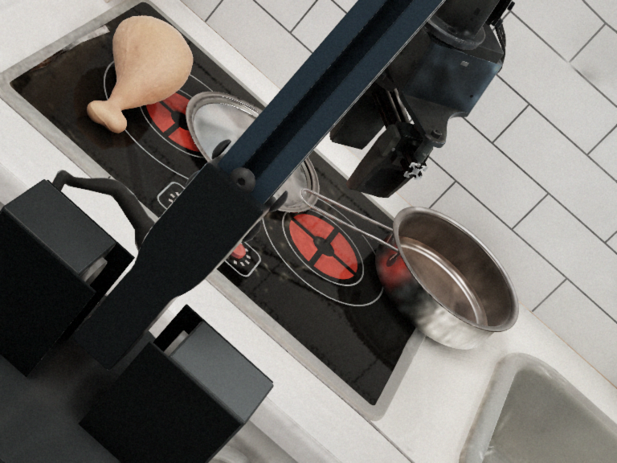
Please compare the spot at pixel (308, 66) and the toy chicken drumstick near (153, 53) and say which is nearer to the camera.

The spot at pixel (308, 66).

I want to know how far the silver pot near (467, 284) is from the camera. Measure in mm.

925 mm.

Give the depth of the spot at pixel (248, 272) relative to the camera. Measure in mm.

788 mm.

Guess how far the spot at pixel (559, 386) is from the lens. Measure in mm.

922 mm.

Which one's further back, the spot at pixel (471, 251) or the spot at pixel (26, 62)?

The spot at pixel (471, 251).

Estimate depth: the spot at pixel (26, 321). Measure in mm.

483 mm.

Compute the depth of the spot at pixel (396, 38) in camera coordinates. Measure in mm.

445 mm.

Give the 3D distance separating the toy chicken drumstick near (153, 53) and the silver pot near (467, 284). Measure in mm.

261 mm.

